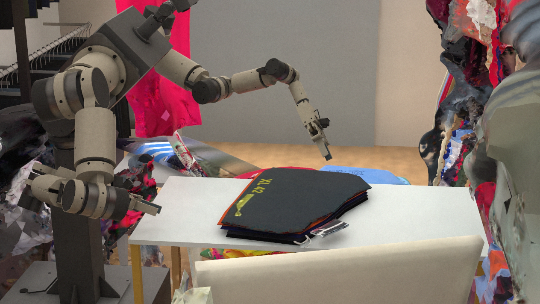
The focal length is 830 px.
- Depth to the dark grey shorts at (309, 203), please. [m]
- Around 2.24 m.
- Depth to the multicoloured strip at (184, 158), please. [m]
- Around 3.28 m.
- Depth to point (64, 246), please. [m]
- Around 2.63 m.
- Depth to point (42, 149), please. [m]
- Around 2.84 m.
